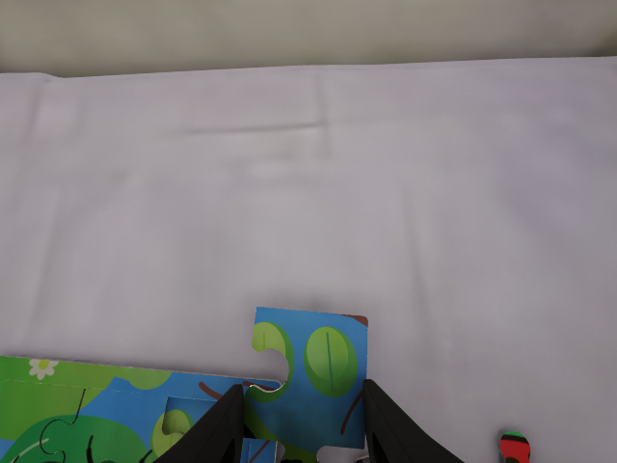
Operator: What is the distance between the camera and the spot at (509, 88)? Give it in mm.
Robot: 199 mm
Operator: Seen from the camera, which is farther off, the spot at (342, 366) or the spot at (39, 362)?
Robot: the spot at (39, 362)
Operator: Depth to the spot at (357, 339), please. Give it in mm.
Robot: 105 mm
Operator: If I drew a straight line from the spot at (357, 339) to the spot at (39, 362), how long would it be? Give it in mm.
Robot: 160 mm
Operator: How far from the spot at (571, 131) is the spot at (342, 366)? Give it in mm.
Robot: 208 mm
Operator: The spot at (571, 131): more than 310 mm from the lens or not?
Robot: no
